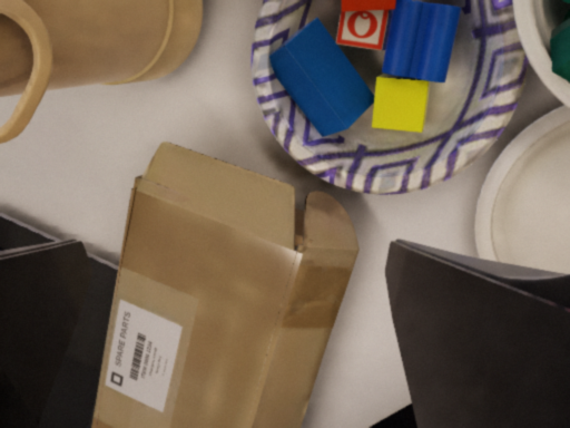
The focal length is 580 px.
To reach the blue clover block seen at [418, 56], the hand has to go right.
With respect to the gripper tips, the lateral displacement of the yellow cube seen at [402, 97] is 7.8 cm right.
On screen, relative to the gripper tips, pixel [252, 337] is lower.
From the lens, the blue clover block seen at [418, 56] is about 31.4 cm away.
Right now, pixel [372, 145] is 23.9 cm from the gripper tips.
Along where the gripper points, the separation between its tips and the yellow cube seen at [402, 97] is 18.5 cm.
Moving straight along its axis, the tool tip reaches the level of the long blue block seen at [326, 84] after 19.1 cm.
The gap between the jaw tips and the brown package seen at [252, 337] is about 24.9 cm.
